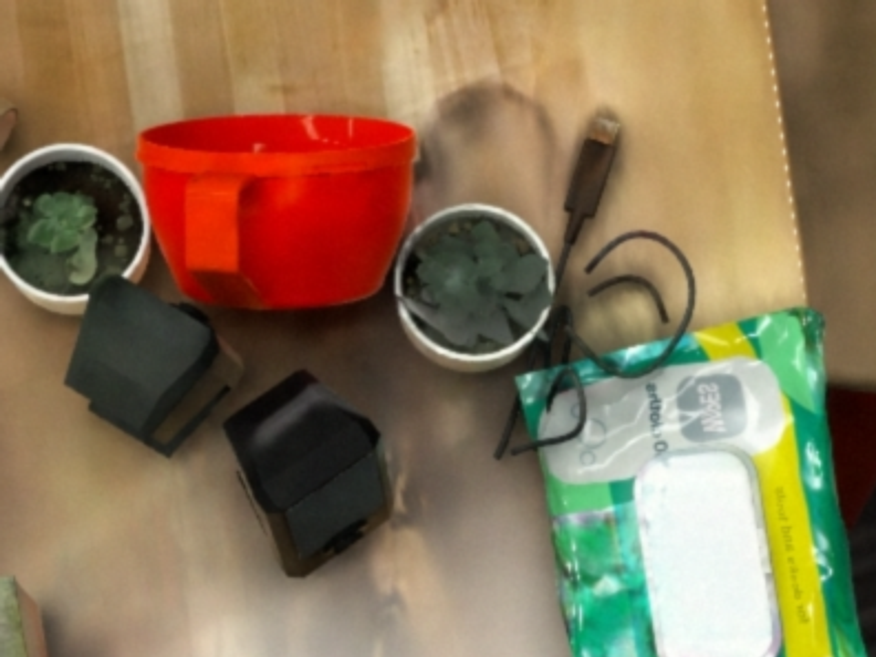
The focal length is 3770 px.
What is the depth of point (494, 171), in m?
1.959
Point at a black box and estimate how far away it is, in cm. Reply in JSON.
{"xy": [144, 383], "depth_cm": 177.0}
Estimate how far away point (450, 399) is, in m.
1.943
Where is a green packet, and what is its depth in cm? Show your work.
Pixel: (746, 578)
Endpoints: (557, 598), (849, 551)
Span in pixels = √((849 - 557)² + (598 - 551)²) = 296 px
True span ≈ 15.0 cm
Depth = focal length × true span / span in pixels = 3770 × 15.0 / 296 = 191.0 cm
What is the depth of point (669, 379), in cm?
193.3
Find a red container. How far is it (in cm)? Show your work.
Pixel: (297, 175)
Endpoints: (148, 212), (406, 212)
Span in pixels = 406 - 148 = 258 px
True span ≈ 12.6 cm
Depth = focal length × true span / span in pixels = 3770 × 12.6 / 258 = 184.1 cm
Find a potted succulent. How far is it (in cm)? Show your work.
Pixel: (465, 293)
Endpoints: (474, 203), (474, 371)
Span in pixels = 371 - 203 = 168 px
True span ≈ 8.5 cm
Depth = focal length × true span / span in pixels = 3770 × 8.5 / 168 = 190.7 cm
